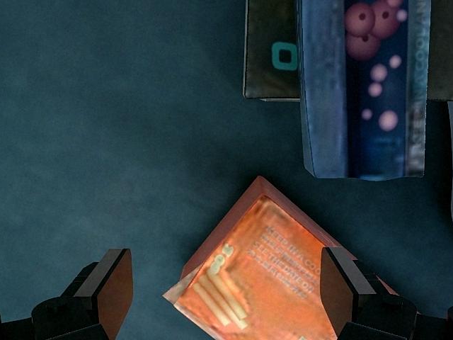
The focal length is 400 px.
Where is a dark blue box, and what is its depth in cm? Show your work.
Pixel: (350, 60)
Opposite edges: (299, 90), (426, 90)
Span in pixels = 426 − 299 = 127 px
Physical span ≈ 4.9 cm
Distance from the camera = focal length × physical span / span in pixels = 400 × 4.9 / 127 = 15.4 cm
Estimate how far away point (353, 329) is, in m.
0.085
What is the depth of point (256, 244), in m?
0.224
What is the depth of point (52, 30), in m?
0.251
